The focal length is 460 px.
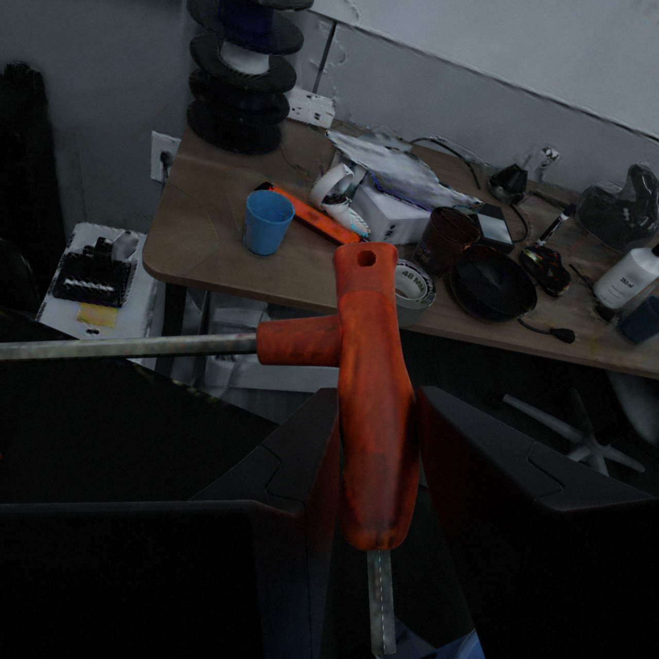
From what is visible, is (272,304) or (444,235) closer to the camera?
(444,235)

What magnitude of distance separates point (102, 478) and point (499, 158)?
4.209 feet

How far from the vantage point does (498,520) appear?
0.218 ft

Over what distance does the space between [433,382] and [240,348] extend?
1.639 metres

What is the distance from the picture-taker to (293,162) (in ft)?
3.193

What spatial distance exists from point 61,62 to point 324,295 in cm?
87.6

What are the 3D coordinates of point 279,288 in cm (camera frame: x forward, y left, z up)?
(74.9, 8.1, 6.6)

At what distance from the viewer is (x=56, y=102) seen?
1141mm

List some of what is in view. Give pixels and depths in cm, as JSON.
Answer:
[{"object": "chair", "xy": [624, 393], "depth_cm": 119.3}, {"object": "filament spool", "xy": [235, 102], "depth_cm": 87.5}, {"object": "black bowl", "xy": [514, 294], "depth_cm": 90.1}, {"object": "pump bottle", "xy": [616, 294], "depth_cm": 99.3}, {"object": "small blue cup", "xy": [261, 241], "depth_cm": 74.4}, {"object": "white curved gadget", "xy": [351, 221], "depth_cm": 85.7}]

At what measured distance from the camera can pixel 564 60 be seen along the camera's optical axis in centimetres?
106.9

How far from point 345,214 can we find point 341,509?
794 mm

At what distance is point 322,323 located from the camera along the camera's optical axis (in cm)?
11.8

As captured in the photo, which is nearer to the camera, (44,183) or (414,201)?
(414,201)

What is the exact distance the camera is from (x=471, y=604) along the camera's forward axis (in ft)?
0.257

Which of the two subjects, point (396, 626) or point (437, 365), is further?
point (437, 365)

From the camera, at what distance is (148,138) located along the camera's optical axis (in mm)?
1215

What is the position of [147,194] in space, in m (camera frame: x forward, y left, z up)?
(1.353, 0.529, 0.392)

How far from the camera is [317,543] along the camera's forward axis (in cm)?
6.9
